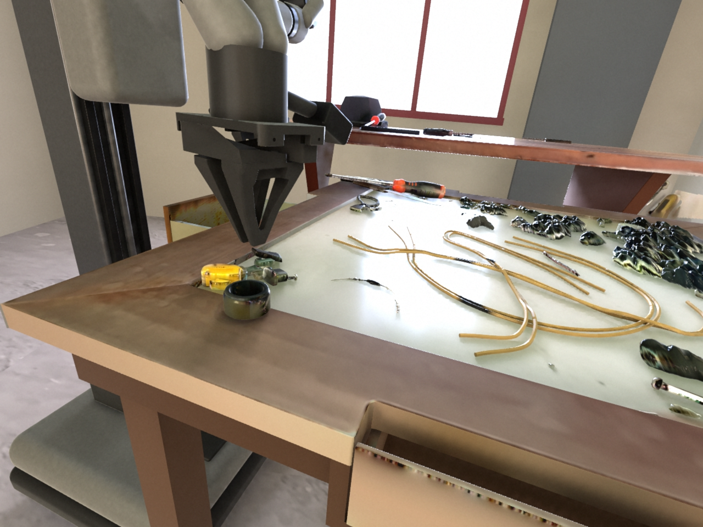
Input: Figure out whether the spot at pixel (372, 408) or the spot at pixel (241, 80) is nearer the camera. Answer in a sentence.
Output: The closer one is the spot at pixel (372, 408).
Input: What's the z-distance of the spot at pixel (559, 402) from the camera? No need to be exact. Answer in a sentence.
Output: It's about 0.21m away.
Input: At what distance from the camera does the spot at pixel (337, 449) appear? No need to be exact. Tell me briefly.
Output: Looks like 0.18m.
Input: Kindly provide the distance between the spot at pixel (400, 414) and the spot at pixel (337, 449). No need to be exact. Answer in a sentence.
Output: It's about 0.04m.
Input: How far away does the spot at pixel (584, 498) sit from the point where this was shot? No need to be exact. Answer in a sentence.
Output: That's 0.17m.
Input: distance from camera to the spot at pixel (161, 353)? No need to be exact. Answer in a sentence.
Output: The depth is 0.22m.
